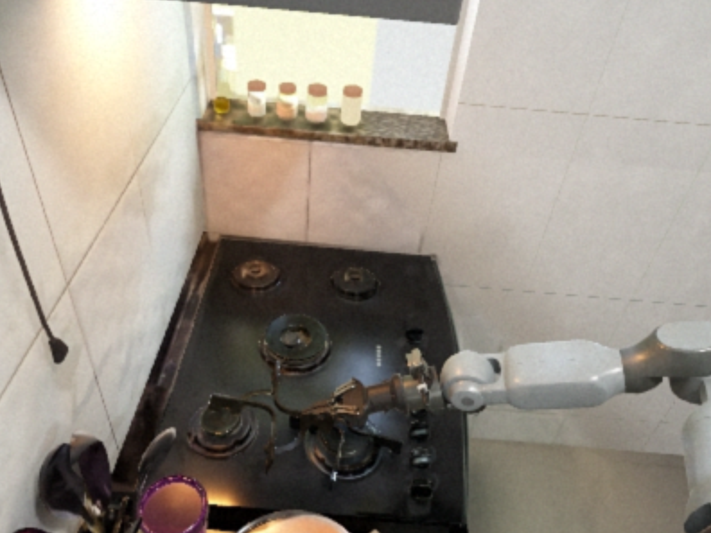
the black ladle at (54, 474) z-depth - 84 cm
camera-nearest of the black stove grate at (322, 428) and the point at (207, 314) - the black stove grate at (322, 428)
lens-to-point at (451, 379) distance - 102 cm
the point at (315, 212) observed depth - 164 cm
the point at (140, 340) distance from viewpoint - 119 cm
